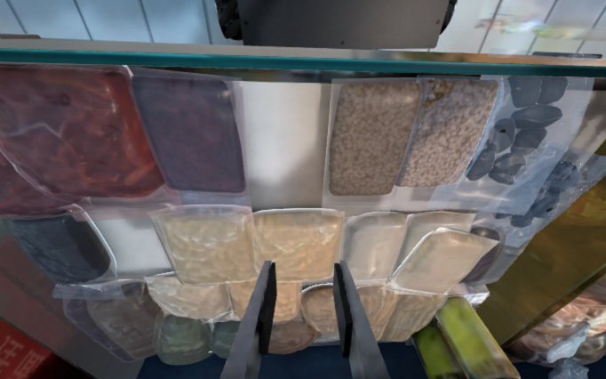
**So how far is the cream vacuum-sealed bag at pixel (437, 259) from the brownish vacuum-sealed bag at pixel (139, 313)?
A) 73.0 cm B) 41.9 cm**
B)

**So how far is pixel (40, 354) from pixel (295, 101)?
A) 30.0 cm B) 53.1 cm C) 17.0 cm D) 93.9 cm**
B)

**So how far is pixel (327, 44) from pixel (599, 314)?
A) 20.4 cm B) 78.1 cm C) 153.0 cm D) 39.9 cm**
B)

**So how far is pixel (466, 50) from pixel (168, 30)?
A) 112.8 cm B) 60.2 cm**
A)

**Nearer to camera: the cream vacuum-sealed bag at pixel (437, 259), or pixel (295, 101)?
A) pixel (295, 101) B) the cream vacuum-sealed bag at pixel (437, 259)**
A)

